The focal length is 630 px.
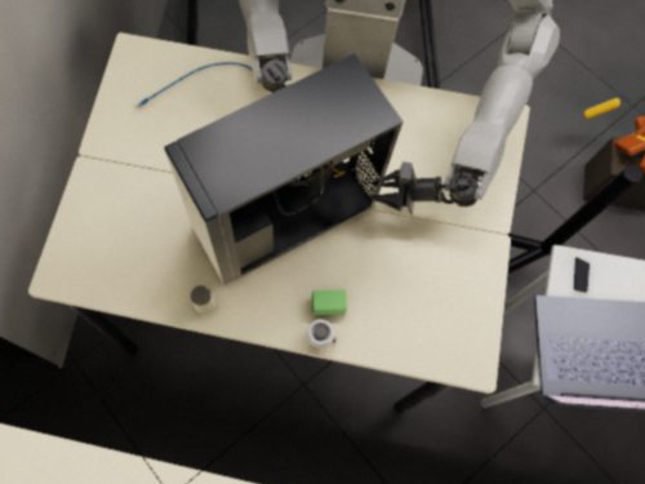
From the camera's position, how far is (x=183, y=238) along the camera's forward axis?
1593mm

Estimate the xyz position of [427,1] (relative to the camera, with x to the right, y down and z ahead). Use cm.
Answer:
(43.5, -100.7, 271.0)

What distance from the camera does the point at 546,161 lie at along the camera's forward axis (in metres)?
2.641

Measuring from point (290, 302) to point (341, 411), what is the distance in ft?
2.725

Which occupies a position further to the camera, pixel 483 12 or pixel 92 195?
pixel 483 12

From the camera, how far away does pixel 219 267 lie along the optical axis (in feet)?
4.671

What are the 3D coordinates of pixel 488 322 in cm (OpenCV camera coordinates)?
(40.0, 19.5, 156.7)

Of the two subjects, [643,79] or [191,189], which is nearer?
[191,189]

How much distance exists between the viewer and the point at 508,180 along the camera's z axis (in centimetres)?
170.9

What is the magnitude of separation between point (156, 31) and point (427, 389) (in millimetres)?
1957

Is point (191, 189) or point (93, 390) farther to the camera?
point (93, 390)

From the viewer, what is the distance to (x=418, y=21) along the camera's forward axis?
285.7cm

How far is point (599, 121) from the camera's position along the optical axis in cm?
272.2

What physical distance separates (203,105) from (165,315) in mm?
609

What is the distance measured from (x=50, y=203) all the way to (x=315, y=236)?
0.906m

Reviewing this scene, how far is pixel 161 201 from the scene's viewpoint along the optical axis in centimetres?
162.5

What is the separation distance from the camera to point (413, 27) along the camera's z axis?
9.329 ft
